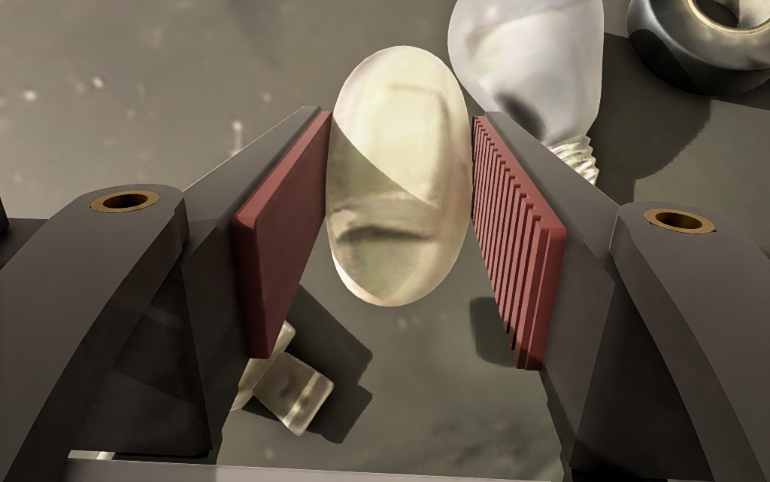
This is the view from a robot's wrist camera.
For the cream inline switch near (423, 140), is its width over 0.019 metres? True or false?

true

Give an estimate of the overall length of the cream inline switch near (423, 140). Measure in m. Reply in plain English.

The longest measurement of the cream inline switch near (423, 140) is around 0.061 metres.

